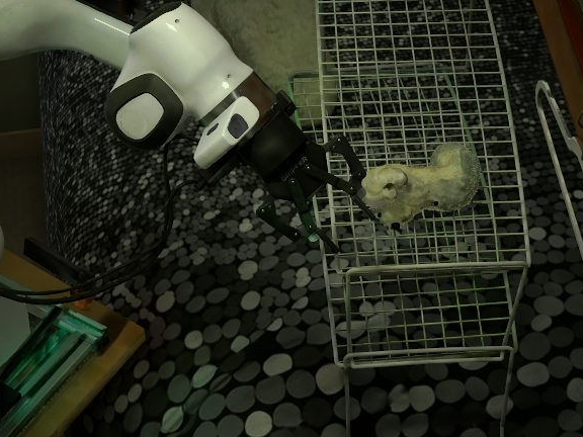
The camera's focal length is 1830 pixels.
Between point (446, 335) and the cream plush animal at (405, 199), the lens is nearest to the cream plush animal at (405, 199).
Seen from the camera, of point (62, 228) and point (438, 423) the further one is point (62, 228).
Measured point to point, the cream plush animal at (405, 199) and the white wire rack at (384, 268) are 0.09 m apart.
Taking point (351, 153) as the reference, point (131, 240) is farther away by 0.70 m.
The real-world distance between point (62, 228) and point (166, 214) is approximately 0.79 m.
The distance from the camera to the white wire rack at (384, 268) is 2.30 m.
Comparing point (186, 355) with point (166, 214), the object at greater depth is point (186, 355).
